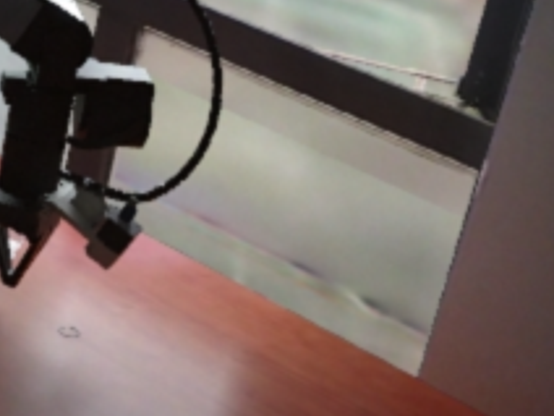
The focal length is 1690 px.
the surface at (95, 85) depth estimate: 1.52 metres
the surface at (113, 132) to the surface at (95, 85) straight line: 0.05 metres
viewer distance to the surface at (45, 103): 1.51 metres
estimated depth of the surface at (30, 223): 1.52 metres
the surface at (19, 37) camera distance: 1.47 metres
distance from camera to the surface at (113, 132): 1.54 metres
